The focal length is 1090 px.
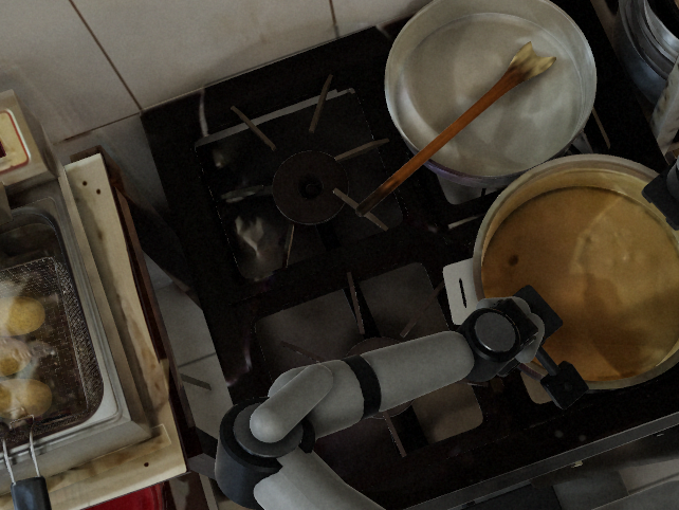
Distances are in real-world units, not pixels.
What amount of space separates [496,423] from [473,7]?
622 mm

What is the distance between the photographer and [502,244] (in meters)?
1.50

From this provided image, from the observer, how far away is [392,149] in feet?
5.38

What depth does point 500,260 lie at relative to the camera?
58.85 inches

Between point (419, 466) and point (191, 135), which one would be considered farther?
point (191, 135)

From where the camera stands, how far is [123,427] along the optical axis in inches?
53.96

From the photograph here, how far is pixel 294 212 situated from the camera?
1656mm

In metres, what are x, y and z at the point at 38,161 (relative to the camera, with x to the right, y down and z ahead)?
(-0.386, -0.120, 1.398)

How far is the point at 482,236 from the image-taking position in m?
1.42

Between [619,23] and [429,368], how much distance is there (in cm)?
77.8

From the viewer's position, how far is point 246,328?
1581 millimetres

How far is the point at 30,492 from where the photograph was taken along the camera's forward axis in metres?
1.33

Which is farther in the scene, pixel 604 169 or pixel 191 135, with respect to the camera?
pixel 191 135

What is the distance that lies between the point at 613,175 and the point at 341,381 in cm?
60.0

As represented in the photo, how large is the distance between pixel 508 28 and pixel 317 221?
16.20 inches

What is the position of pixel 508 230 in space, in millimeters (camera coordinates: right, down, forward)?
(234, -34, 1506)

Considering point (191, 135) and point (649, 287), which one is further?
point (191, 135)
